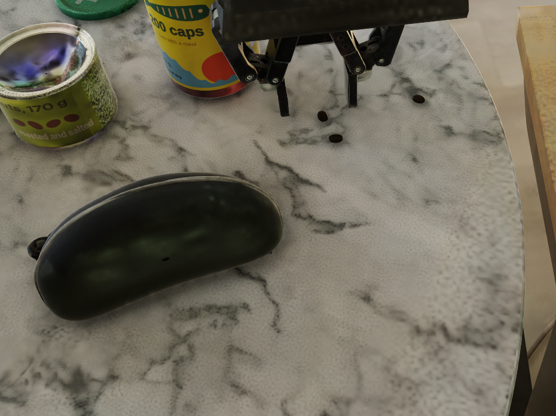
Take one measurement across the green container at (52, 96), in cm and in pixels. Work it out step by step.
True size ~ 10.5 cm
Opposite edges: (24, 27), (73, 147)
Size in the image = sqrt((73 - 24)**2 + (147 - 27)**2) = 130 px
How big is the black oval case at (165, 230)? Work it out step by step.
True size ~ 15.6 cm
Opposite edges: (34, 278), (268, 194)
Size in the image = sqrt((268 - 34)**2 + (278 - 194)**2) = 249 px
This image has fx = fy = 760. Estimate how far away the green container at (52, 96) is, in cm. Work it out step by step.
Depth = focal length * true size / size in the image = 760 * 10.5 / 130 = 61.4 cm
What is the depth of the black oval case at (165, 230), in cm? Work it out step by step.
Depth = focal length * true size / size in the image = 760 * 15.6 / 249 = 47.6 cm
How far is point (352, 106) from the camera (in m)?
0.604
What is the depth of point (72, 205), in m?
0.575
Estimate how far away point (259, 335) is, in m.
0.503
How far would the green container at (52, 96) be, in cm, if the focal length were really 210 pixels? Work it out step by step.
Depth = focal length * true size / size in the image = 210 * 10.5 / 130 = 17.0 cm
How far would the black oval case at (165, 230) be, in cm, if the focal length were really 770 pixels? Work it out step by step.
Depth = focal length * true size / size in the image = 770 * 15.6 / 249 = 48.2 cm
